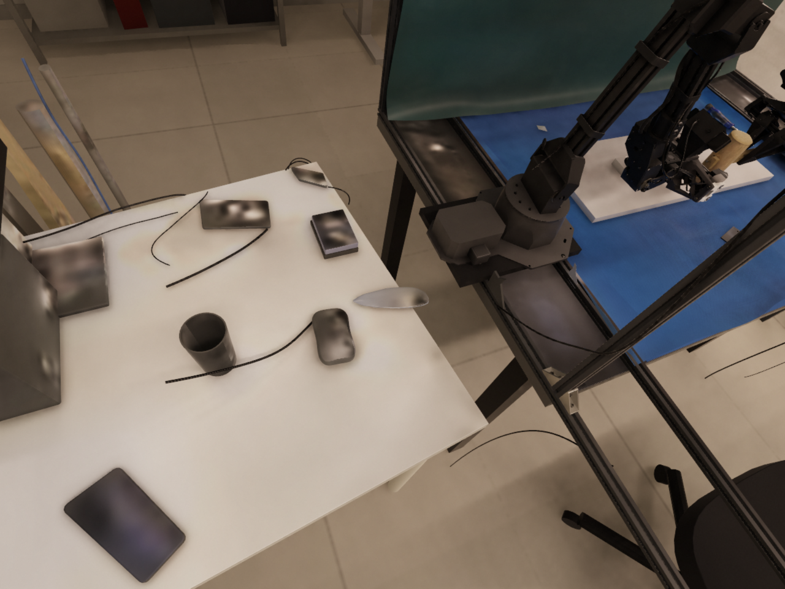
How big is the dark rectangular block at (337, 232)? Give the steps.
Actual size ≈ 7.0 cm
Opposite edges: (317, 240), (351, 227)
Size in the image = √((351 - 317)² + (240 - 227)²) = 36 px
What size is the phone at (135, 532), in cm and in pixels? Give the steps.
Actual size ≈ 14.2 cm
Opposite edges: (89, 486), (165, 562)
Size in the image = √((165 - 89)² + (562 - 486)²) = 107 px
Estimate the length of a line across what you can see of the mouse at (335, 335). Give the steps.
Actual size ≈ 5.7 cm
Opposite edges: (315, 340), (350, 333)
Size in the image = √((350 - 315)² + (340 - 333)²) = 36 px
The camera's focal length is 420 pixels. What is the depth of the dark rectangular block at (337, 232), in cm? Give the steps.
Distance from the camera = focal length × actual size / size in the image = 420 × 7.0 / 36 = 81.7 cm
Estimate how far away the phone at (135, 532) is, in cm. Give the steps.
Distance from the camera = focal length × actual size / size in the image = 420 × 14.2 / 107 = 55.7 cm
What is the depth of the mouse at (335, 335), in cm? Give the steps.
Distance from the camera = focal length × actual size / size in the image = 420 × 5.7 / 36 = 66.5 cm
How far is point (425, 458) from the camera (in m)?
0.624
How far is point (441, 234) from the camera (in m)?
0.754
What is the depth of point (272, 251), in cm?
78.9
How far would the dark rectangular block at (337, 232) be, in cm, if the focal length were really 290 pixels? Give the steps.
Distance from the camera = focal length × actual size / size in the image = 290 × 7.0 / 36 = 56.4 cm
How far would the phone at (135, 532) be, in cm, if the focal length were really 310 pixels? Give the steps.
Distance from the camera = focal length × actual size / size in the image = 310 × 14.2 / 107 = 41.1 cm
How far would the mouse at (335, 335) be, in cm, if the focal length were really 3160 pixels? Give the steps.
Distance from the camera = focal length × actual size / size in the image = 3160 × 5.7 / 36 = 500.3 cm
